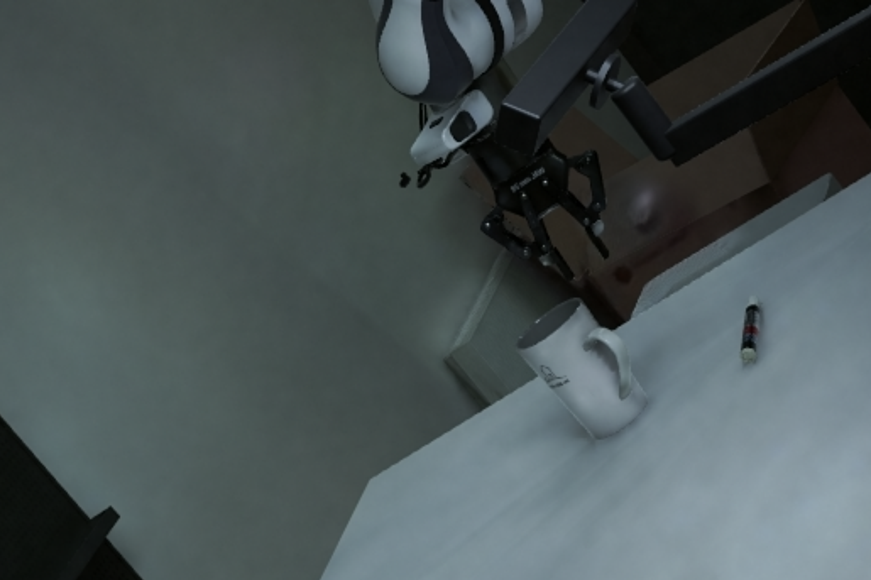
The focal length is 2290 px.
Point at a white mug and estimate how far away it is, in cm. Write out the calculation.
Pixel: (574, 333)
Edges: (543, 316), (633, 419)
Apparent size = sqrt((633 - 543)**2 + (419 - 316)**2) = 137 px
Physical size ~ 14.7 cm
Distance = focal length * physical size / apparent size = 2290 * 14.7 / 137 = 245.7 cm
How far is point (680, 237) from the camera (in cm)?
390.0
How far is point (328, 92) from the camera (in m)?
3.922
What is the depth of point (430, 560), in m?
2.415
